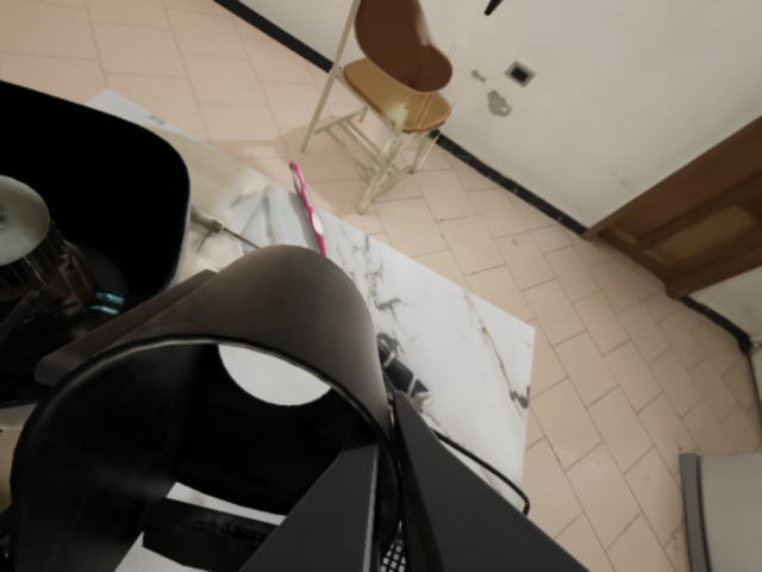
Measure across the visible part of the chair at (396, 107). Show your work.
Real size: about 54.1 cm
Edge pixels: (325, 82), (445, 125)
Size in pixels = sqrt((445 - 325)^2 + (125 - 82)^2) = 127 px
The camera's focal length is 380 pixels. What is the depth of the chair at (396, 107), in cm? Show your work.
Distance = focal length * real size / size in pixels = 380 * 54.1 / 127 = 161.9 cm
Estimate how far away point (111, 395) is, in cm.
10.0
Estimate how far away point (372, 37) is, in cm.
131.7
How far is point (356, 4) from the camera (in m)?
1.278
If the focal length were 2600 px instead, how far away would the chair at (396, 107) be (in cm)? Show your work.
Distance = focal length * real size / size in pixels = 2600 * 54.1 / 127 = 1107.6 cm
